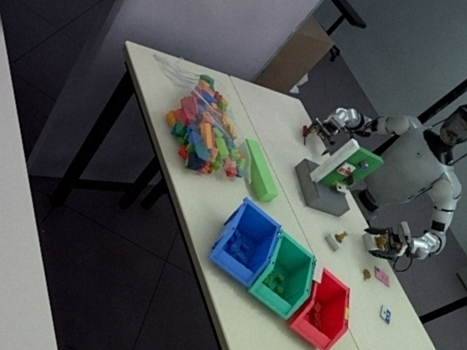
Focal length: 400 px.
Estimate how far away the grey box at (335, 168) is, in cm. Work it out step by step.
Real size ≈ 23.9 cm
Opposite edges: (308, 207), (356, 141)
Size in pixels = √((356 - 308)² + (207 - 141)²) = 82 px
Distance from the camera = focal length × real size / size in pixels = 400 × 23.9 / 82 = 116.6 cm
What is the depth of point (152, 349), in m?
1.455
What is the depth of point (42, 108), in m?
1.726
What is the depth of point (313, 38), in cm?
164.5
